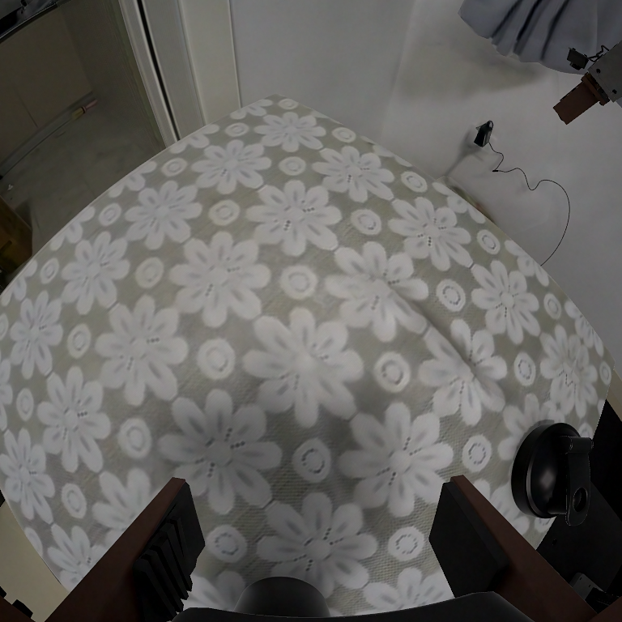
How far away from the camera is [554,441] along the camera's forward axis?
0.183 metres

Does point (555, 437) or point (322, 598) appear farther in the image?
point (555, 437)

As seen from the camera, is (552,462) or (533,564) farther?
(552,462)

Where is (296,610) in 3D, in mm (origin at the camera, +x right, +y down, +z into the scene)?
(-8, 174, 115)

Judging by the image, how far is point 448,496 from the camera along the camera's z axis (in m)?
0.068

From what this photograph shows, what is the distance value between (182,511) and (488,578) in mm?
77

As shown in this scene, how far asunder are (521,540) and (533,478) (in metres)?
0.210

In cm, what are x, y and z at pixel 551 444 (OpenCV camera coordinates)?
(20.4, 11.3, 18.3)

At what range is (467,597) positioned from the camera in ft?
0.039

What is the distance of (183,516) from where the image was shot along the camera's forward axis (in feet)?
0.210

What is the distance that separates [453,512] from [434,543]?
0.064ft

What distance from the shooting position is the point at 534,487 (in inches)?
6.77

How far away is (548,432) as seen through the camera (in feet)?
0.629

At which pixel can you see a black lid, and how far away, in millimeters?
[549,490], 165 millimeters

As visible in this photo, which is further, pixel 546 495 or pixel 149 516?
pixel 546 495

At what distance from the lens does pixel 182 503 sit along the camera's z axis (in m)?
0.065

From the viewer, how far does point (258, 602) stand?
0.123 meters
